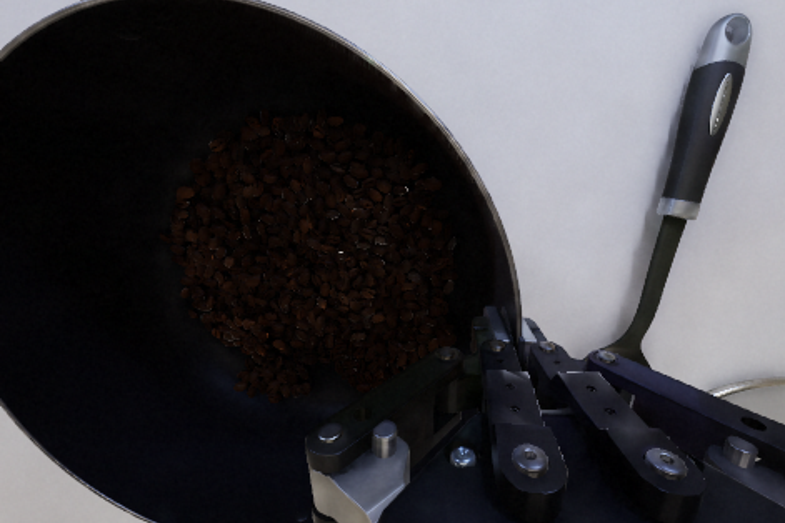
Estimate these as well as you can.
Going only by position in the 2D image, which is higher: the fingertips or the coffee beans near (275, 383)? The fingertips
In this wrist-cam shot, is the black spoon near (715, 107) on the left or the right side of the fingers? Right
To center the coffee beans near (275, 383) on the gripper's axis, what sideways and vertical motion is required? Left by 14.7 cm, then down by 8.0 cm
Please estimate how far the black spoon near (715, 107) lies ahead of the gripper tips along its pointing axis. 8.8 cm
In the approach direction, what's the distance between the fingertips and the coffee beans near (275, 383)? 6.6 cm
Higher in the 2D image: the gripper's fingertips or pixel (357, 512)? The gripper's fingertips
